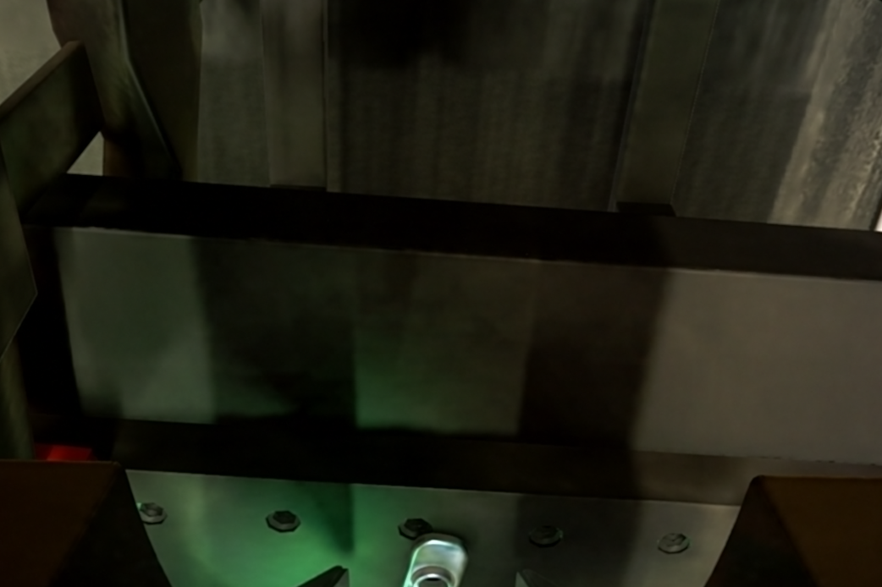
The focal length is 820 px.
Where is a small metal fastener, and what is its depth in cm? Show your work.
Pixel: (446, 559)
Edge pixels: (405, 566), (460, 582)
Span in the image = sqrt((460 - 405)^2 + (582 - 566)^2) = 57 px
True span: about 1.2 cm
Distance from the camera = focal length * true span / span in the image = 820 * 1.2 / 57 = 17.3 cm
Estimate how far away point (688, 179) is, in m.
1.10
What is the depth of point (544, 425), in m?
0.16
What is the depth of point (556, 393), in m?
0.16
